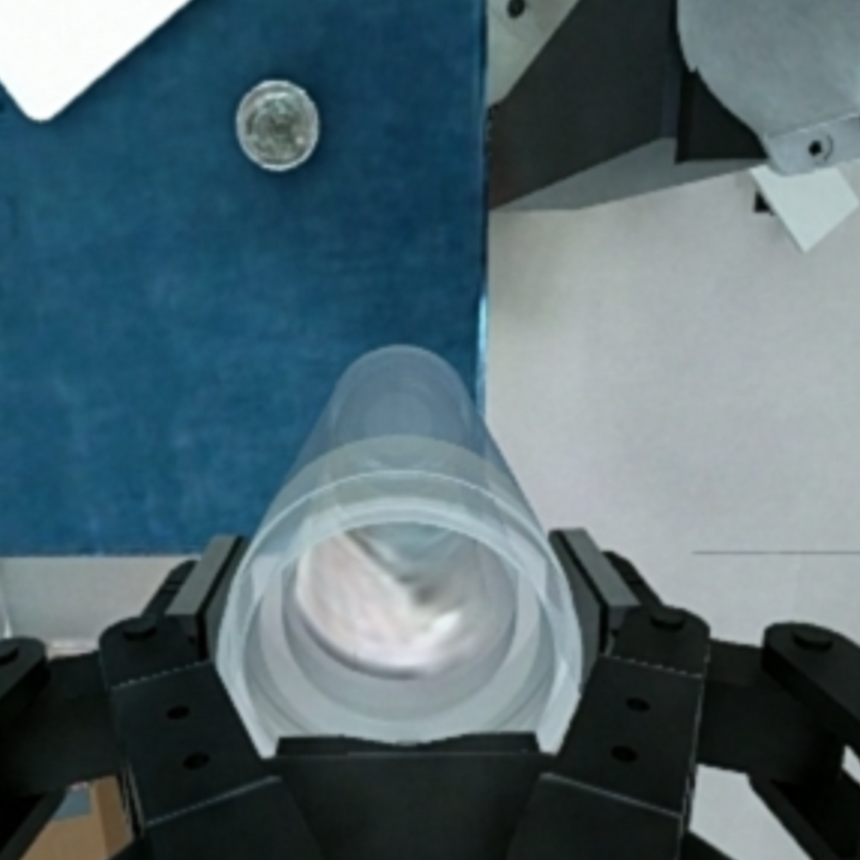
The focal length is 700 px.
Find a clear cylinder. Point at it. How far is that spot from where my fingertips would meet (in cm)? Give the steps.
Where the fingertips would meet: pixel (399, 579), depth ≈ 15.1 cm
Clear cylinder: pixel (418, 421), depth ≈ 15.9 cm
Ahead = object depth - fingertip depth = 15.9 - 15.1 = 0.8 cm
Right of the fingertips ≈ 0.4 cm
Down from the fingertips ≈ -3.3 cm
Distance = sqrt(ahead^2 + right^2 + down^2) = sqrt(0.8^2 + 0.4^2 + (-3.3)^2) = 3.4 cm
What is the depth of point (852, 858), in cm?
8.7
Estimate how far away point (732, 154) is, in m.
0.405
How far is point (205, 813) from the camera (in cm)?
6.1
